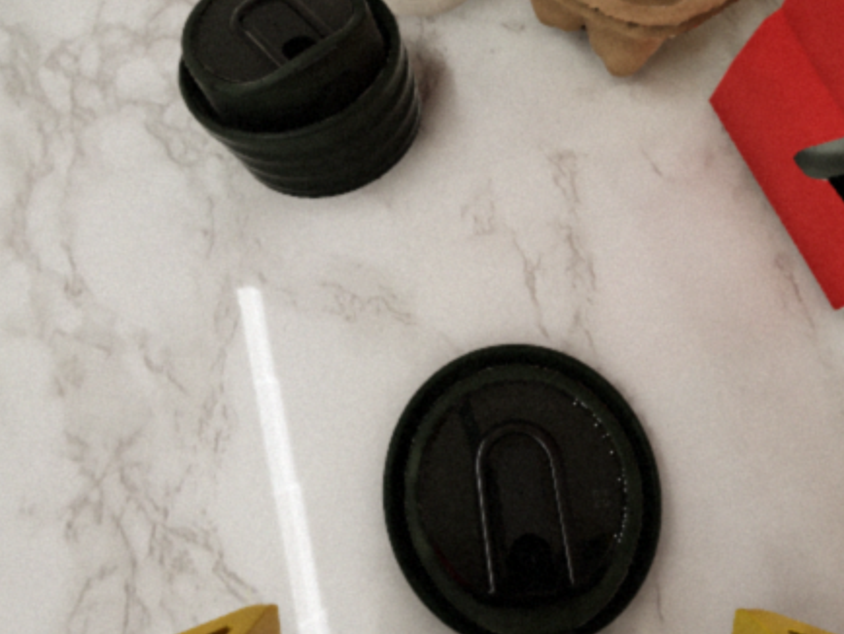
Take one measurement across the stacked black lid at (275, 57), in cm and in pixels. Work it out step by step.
Real span ≈ 8.1 cm
Endpoints: (181, 57), (404, 57)
Span in the image = 404 - 181 = 223 px
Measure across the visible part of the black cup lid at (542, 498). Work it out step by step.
Real span ≈ 8.9 cm
Endpoints: (383, 498), (663, 498)
Span in the image = 663 - 383 = 280 px
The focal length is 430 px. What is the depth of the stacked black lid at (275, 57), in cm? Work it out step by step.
Depth = focal length × real span / span in the image = 430 × 8.1 / 223 = 15.6 cm
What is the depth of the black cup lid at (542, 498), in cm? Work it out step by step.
Depth = focal length × real span / span in the image = 430 × 8.9 / 280 = 13.7 cm
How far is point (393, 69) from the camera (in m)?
0.17
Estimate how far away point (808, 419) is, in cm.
14.9
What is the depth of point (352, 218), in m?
0.19
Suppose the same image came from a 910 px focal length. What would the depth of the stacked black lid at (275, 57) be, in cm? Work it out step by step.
Depth = focal length × real span / span in the image = 910 × 8.1 / 223 = 33.1 cm
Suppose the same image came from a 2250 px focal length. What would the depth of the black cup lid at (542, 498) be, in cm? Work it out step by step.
Depth = focal length × real span / span in the image = 2250 × 8.9 / 280 = 71.5 cm
